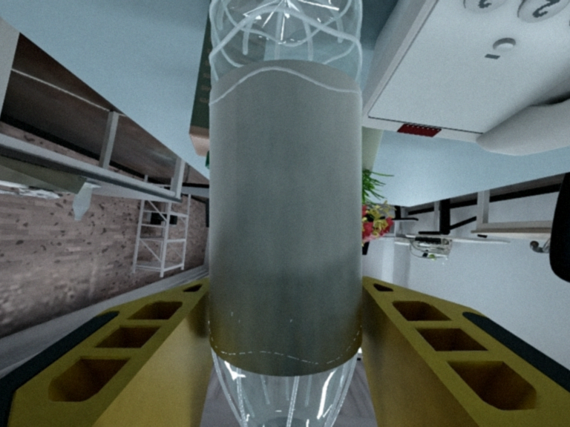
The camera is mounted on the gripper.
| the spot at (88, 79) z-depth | 31 cm |
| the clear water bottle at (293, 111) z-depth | 6 cm |
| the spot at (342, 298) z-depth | 6 cm |
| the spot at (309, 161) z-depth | 6 cm |
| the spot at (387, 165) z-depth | 51 cm |
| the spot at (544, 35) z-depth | 12 cm |
